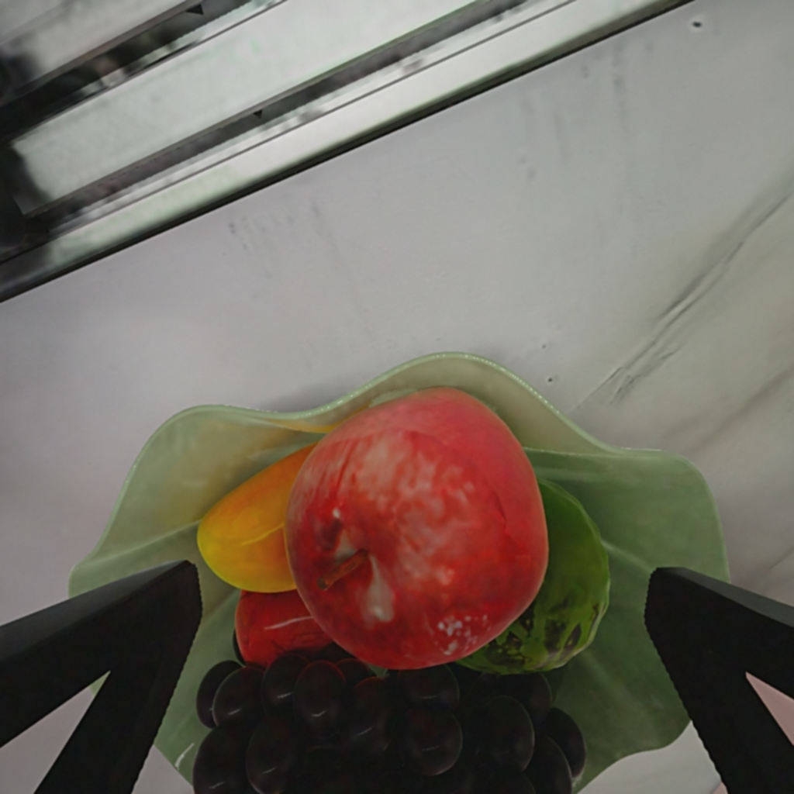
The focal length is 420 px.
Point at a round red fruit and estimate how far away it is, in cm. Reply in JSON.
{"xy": [435, 540], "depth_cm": 7.9}
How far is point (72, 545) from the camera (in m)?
0.205
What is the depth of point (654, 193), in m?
0.143
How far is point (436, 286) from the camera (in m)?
0.156
